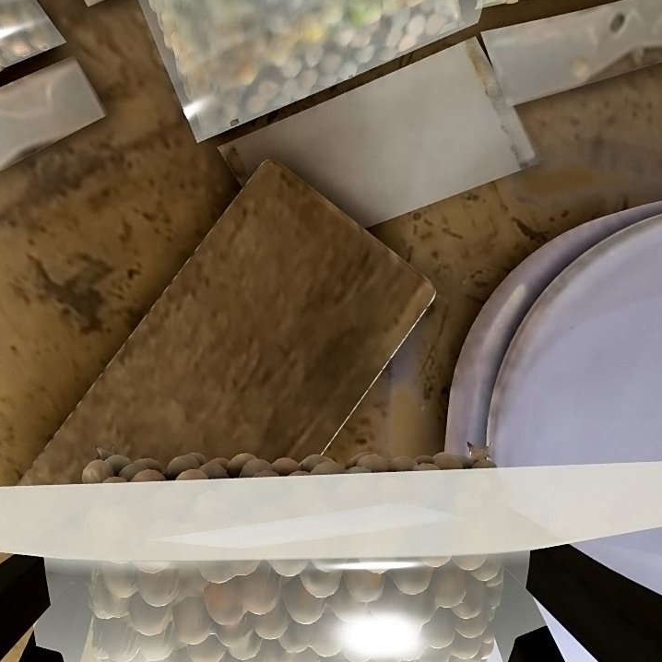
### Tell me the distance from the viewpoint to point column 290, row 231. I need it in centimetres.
approximately 15.0 centimetres

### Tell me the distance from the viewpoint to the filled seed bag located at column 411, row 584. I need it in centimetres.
approximately 8.1 centimetres

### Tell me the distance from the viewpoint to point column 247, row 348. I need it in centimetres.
approximately 15.1 centimetres

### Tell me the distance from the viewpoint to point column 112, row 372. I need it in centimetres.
approximately 14.7 centimetres

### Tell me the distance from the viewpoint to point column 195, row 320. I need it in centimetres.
approximately 14.9 centimetres

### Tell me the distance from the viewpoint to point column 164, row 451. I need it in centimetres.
approximately 15.1 centimetres

